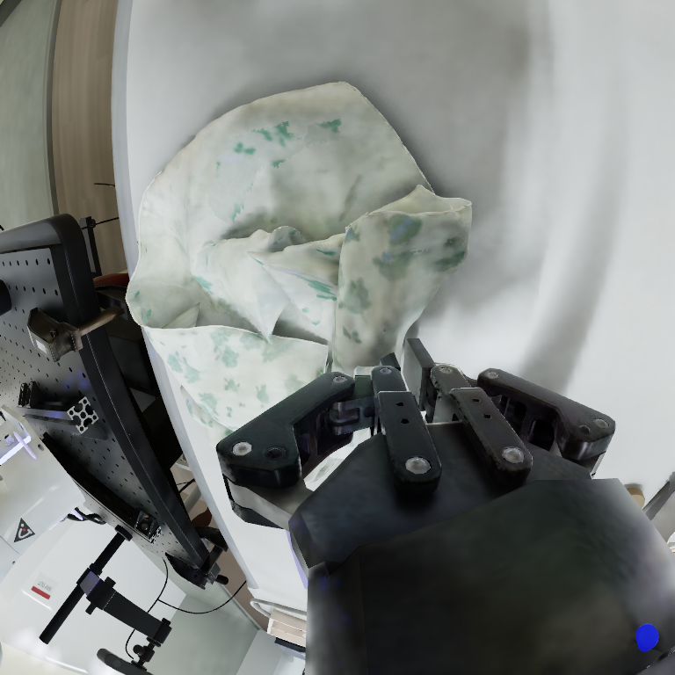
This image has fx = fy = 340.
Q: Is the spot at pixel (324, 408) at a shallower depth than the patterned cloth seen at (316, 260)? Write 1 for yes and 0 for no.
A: 1
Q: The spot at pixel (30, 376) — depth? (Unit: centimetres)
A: about 34.8 cm
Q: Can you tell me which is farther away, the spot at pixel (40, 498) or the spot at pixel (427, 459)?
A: the spot at pixel (40, 498)
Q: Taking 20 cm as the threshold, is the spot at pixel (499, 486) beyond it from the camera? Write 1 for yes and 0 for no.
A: 0
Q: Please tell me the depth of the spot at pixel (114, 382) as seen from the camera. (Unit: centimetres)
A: about 30.3 cm
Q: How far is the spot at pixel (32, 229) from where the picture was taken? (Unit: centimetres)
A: about 22.6 cm
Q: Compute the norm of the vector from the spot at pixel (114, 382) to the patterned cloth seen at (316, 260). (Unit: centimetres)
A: about 28.6 cm
